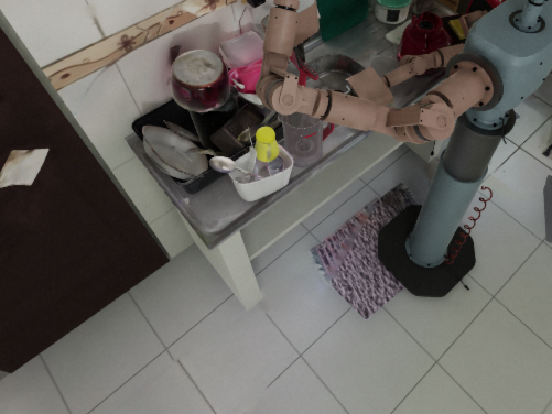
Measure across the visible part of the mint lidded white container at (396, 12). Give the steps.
True size ≈ 15.4 cm
Edges: (375, 2), (411, 2)
Apparent size = 411 - 375 = 36 px
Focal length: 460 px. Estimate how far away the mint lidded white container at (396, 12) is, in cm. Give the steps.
Distance from the camera = focal length × true size / apparent size = 460 × 15.4 / 36 = 196.8 cm
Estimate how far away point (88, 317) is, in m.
2.16
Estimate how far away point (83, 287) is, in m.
1.99
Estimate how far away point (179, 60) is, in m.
1.38
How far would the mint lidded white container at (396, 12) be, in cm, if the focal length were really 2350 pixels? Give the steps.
Distance from the camera = focal length × true size / apparent size = 2350 × 15.4 / 36 = 1005.3 cm
